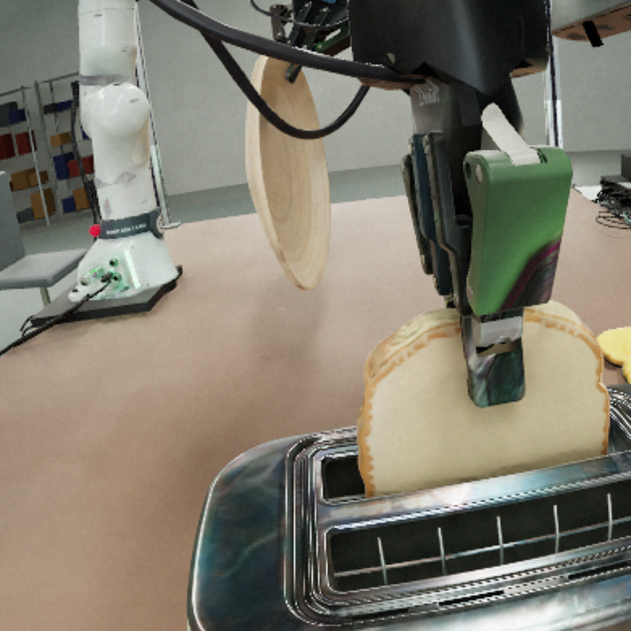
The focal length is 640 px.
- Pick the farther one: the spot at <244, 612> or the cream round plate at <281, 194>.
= cream round plate at <281, 194>
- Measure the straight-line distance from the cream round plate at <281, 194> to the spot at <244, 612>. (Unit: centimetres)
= 64.7
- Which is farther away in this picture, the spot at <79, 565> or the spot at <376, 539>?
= spot at <79, 565>
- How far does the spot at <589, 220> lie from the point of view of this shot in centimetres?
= 132.3
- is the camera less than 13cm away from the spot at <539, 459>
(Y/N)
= N
